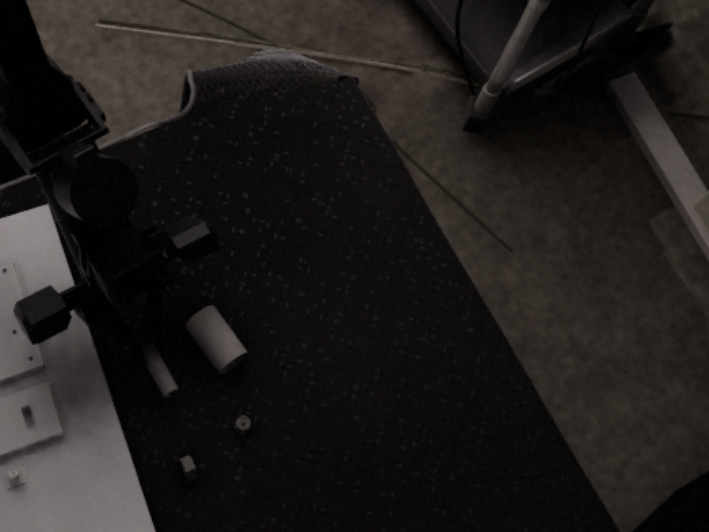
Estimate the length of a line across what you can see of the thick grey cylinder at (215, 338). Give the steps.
True size: about 6.3 cm
Opposite edges: (196, 312), (235, 366)
Apparent size = sqrt((235 - 196)^2 + (366 - 312)^2) = 67 px
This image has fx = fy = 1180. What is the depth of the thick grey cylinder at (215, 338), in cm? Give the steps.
Distance = focal length * true size / apparent size = 1180 * 6.3 / 67 = 111.0 cm
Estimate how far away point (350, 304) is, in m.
1.178
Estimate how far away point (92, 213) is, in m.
0.959
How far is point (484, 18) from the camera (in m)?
2.180
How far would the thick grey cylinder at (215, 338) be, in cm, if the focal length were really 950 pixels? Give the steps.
Distance = focal length * true size / apparent size = 950 * 6.3 / 67 = 89.3 cm
